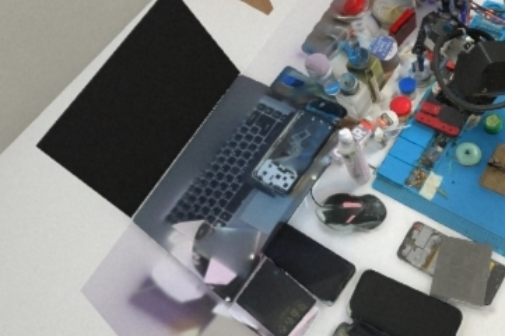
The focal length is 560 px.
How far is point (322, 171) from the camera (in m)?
1.011
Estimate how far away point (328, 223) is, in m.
0.947
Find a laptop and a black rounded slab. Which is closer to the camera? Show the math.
Laptop: pixel (114, 135), depth ≈ 101.2 cm
Black rounded slab: pixel (404, 322), depth ≈ 84.1 cm
Compare the depths: 84.1 < 101.2
Closer to the camera: black rounded slab
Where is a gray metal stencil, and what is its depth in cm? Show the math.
Location: (460, 283)
Edge pixels: (456, 300), (468, 239)
Span in the image = √((468 − 456)² + (300 − 239)²) = 62 px
Actual span ≈ 9.7 cm
Depth = focal length × actual span ÷ span in the image = 560 × 9.7 ÷ 62 = 87.6 cm
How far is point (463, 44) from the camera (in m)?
0.816
